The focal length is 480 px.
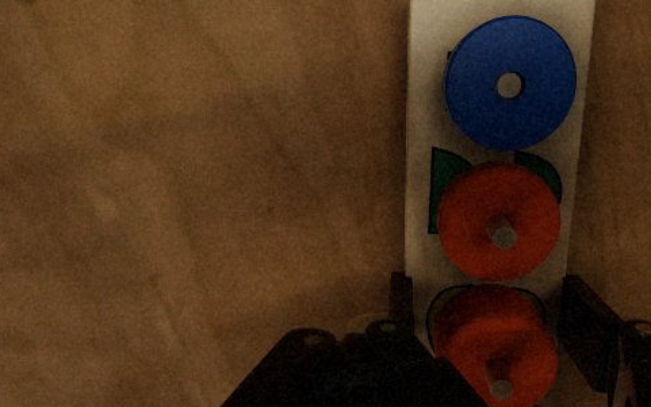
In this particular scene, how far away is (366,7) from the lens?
5.76 inches

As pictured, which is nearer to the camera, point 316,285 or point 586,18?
point 586,18

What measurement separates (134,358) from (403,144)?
0.128m

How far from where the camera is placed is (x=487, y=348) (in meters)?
0.135

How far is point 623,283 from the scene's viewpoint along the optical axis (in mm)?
157

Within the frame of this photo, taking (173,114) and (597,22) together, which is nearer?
(597,22)

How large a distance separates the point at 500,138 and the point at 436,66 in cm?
2.8

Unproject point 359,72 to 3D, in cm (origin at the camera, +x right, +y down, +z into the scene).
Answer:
(1.2, -4.2, 15.2)

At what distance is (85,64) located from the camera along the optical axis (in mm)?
163

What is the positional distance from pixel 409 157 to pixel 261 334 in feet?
0.286

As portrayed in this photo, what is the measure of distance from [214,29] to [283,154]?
4.4 cm

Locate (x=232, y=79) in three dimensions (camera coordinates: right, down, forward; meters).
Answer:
(-0.028, -0.040, 0.158)

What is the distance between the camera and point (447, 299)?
154 mm

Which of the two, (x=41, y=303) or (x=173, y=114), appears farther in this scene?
(x=41, y=303)

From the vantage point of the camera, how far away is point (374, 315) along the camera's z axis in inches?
5.34

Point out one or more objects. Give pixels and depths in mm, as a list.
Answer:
- blue ring (539, 72): 123 mm
- red ring (455, 306): 146 mm

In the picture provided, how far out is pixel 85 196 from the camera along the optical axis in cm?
17.5

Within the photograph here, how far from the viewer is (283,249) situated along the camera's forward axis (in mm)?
171
